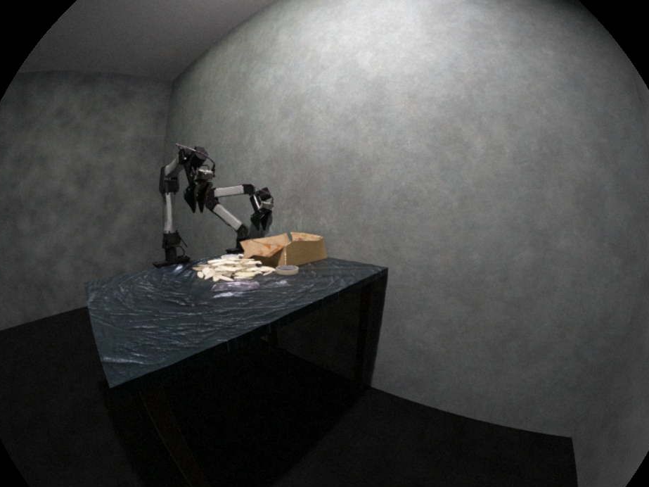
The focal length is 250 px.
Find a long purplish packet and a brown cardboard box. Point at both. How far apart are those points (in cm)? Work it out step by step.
Long purplish packet: pixel (238, 286), depth ≈ 79.8 cm
Brown cardboard box: pixel (295, 250), depth ≈ 111.6 cm
Difference in the image plane ≈ 20.7 cm
Depth difference = 111.6 - 79.8 = 31.8 cm
Distance = √(difference in the image plane² + depth difference²) = √(20.7² + 31.8²) = 37.9 cm
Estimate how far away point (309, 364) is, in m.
1.575
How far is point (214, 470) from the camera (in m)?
0.736
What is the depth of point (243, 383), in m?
1.332
